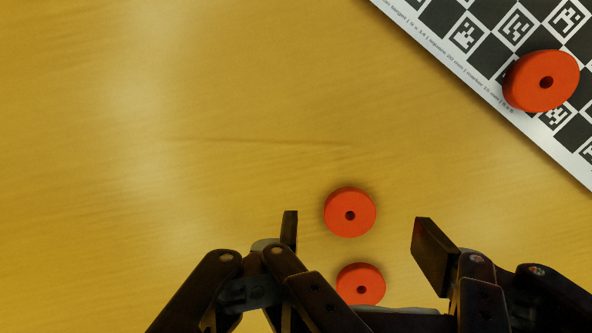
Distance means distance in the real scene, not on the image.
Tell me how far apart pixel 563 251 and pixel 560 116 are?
109mm

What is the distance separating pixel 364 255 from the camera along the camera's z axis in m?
0.23

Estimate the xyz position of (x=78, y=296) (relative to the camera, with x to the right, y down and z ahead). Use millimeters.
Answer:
(-172, 102, 244)

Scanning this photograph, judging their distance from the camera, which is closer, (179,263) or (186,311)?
(186,311)

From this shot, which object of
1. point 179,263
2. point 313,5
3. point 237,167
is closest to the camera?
point 313,5

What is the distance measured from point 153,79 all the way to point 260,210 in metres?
0.11

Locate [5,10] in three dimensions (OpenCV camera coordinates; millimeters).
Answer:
(-177, -95, 188)

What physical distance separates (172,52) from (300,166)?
4.34 inches

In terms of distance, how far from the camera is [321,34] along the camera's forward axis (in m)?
0.19

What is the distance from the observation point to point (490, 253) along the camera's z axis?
23.5 cm

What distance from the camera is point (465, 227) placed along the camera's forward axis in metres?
0.23

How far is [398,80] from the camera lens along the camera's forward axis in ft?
0.66

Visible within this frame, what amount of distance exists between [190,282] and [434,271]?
103mm

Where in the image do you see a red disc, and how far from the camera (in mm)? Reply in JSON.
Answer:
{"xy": [346, 198], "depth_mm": 211}

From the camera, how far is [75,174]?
0.22 metres

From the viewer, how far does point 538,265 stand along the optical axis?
11.5cm

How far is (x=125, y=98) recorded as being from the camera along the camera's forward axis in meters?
0.20

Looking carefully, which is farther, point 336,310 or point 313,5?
point 313,5
